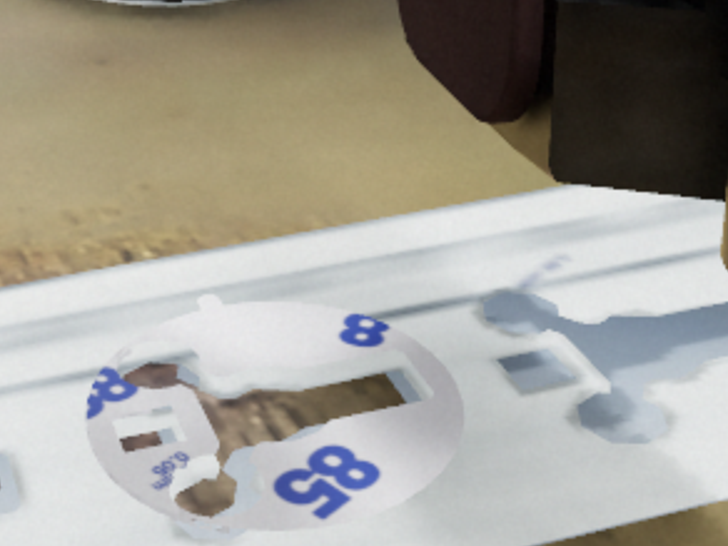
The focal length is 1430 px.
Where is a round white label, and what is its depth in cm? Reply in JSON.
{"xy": [310, 477], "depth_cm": 14.5}
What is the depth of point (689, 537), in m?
0.143
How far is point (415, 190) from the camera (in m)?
0.213
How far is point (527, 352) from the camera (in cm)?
16.8
